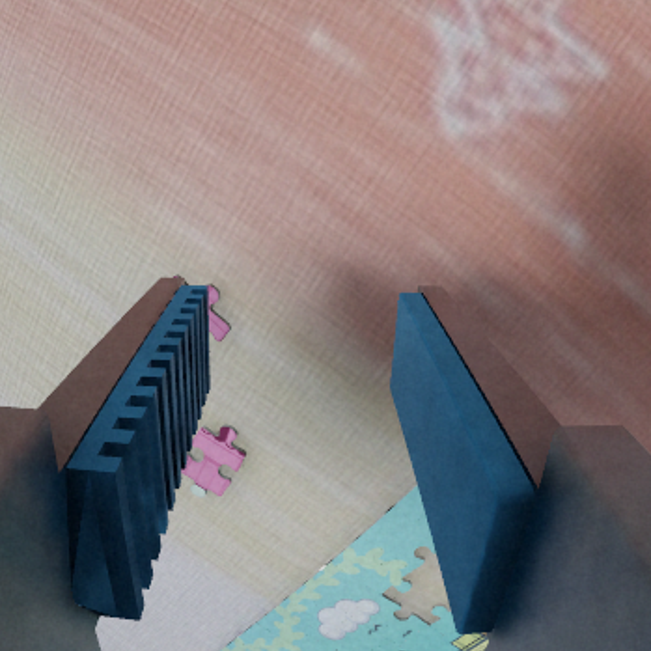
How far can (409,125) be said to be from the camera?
0.408 ft

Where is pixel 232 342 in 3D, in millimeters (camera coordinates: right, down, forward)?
(-24, 4, 154)

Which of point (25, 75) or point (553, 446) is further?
point (25, 75)

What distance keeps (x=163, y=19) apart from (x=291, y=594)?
0.172m

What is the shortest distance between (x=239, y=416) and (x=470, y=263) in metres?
0.075

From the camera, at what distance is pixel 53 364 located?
0.172m

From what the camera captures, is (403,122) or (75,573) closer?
(75,573)

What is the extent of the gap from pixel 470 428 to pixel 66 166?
0.137 m

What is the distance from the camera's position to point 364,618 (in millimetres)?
177

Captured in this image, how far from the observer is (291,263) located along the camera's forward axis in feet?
0.467

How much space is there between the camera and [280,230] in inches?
5.50

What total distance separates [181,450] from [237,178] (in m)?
0.086

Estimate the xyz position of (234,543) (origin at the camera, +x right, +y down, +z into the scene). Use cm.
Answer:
(-2.9, 7.0, 18.0)

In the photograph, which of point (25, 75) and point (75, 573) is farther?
point (25, 75)

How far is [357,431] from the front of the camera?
155 millimetres

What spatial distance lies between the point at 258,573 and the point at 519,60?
0.543ft

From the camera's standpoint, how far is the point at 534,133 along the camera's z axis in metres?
0.119

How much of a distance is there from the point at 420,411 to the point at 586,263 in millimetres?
79

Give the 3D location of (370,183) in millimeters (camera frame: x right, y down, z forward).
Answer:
(10, -32, 131)

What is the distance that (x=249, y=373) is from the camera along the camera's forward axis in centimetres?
15.6

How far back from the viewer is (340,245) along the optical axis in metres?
0.138
